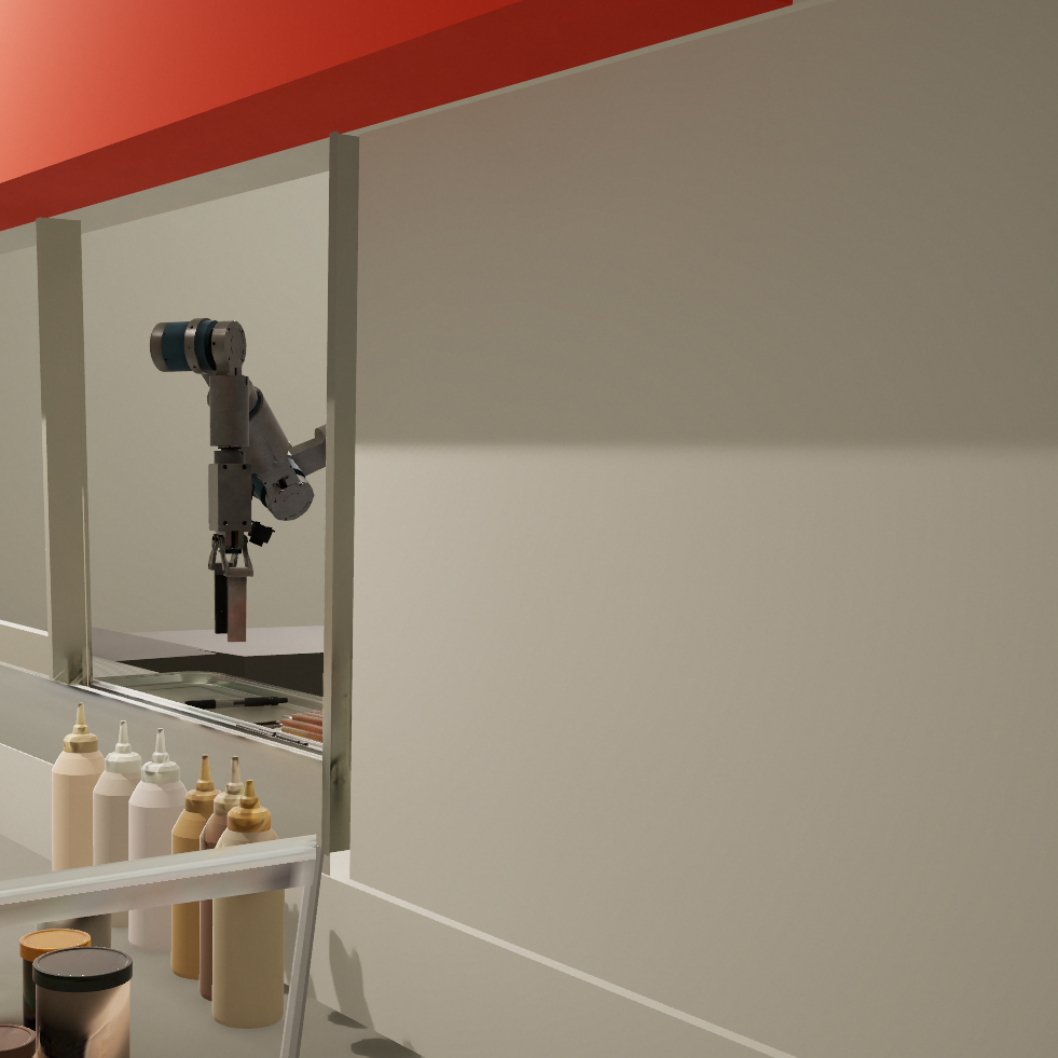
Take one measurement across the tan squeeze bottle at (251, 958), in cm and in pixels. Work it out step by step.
True size ≈ 5.5 cm
Endpoints: (212, 958), (283, 958)
Size in the image = 283 − 212 = 71 px
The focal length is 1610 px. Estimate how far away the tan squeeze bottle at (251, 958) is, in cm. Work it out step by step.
Depth = focal length × true size ÷ size in the image = 1610 × 5.5 ÷ 71 = 124.7 cm
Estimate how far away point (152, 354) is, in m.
1.934
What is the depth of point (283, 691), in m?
2.041
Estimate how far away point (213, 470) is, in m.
1.933
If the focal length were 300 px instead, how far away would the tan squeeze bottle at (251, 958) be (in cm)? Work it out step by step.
Depth = focal length × true size ÷ size in the image = 300 × 5.5 ÷ 71 = 23.2 cm
